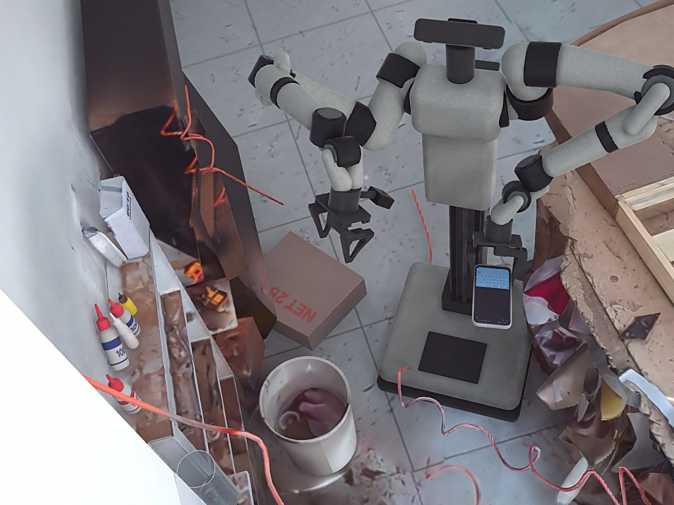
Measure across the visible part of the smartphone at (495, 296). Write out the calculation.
Physical size ≈ 8.4 cm
Edge pixels: (472, 296), (511, 296)
Size in the image = 511 - 472 = 39 px
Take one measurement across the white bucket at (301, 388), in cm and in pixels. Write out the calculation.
Physical size ≈ 27.3 cm
Edge pixels: (263, 422), (352, 410)
Size in the image = √((352 - 263)² + (422 - 410)²) = 90 px
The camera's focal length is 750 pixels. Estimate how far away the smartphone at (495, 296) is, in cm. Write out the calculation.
Depth = focal length × physical size / size in the image = 750 × 8.4 / 39 = 161.5 cm
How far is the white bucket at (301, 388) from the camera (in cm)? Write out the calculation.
Depth = focal length × physical size / size in the image = 750 × 27.3 / 90 = 227.5 cm
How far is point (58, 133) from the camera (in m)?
1.726
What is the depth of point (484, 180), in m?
1.781
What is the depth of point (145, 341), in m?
1.649
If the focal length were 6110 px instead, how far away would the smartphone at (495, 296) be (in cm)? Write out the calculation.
Depth = focal length × physical size / size in the image = 6110 × 8.4 / 39 = 1316.0 cm
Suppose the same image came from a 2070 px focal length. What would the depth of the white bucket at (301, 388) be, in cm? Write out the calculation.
Depth = focal length × physical size / size in the image = 2070 × 27.3 / 90 = 627.9 cm
